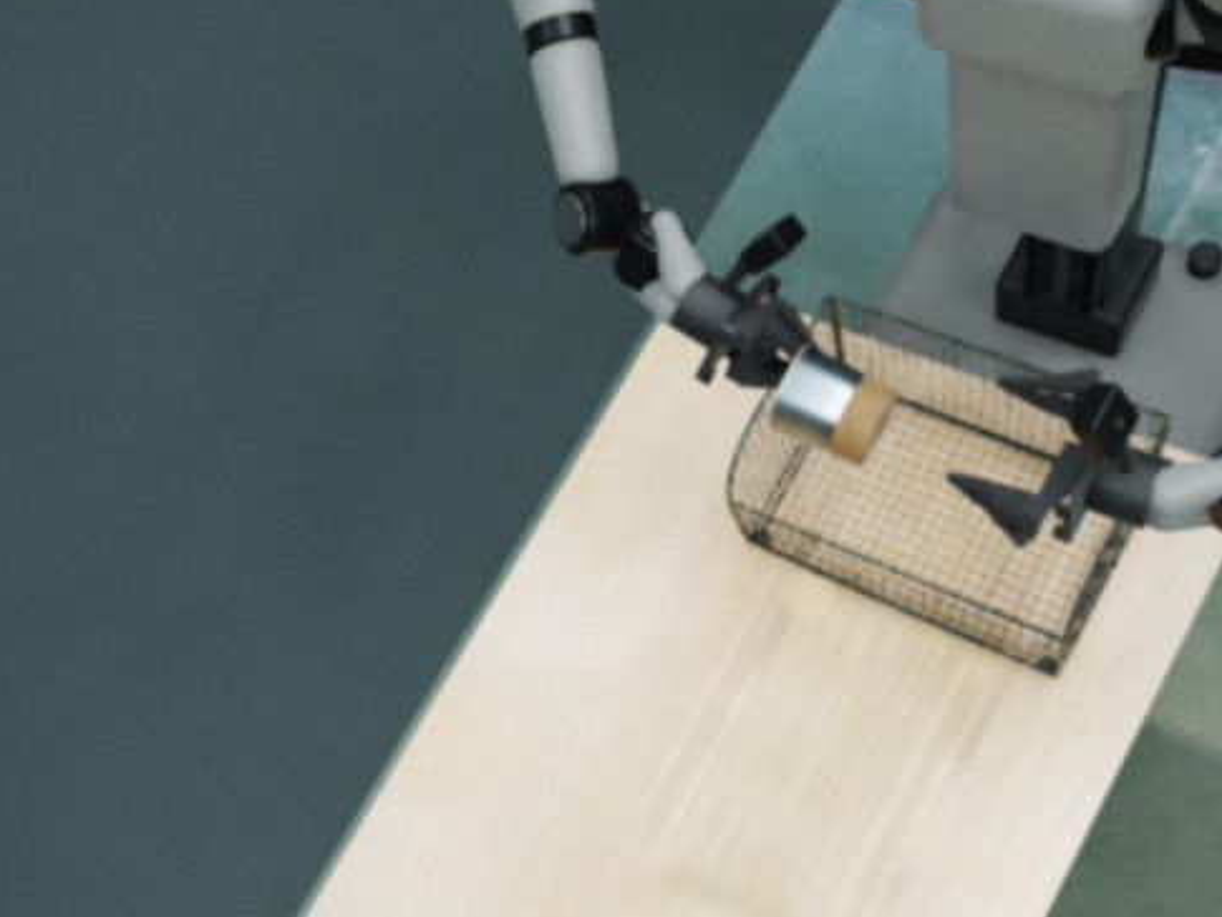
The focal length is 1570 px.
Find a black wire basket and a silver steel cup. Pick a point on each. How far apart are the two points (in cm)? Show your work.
Black wire basket: pixel (1109, 552), depth ≈ 132.8 cm
Silver steel cup: pixel (812, 409), depth ≈ 126.2 cm
Offset across the image ≈ 29.1 cm
Depth offset = 132.8 − 126.2 = 6.6 cm
Straight-line distance = √(offset across the image² + depth offset²) = √(29.1² + 6.6²) = 29.8 cm
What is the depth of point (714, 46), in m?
2.503
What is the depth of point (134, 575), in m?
2.459
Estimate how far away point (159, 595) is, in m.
2.432
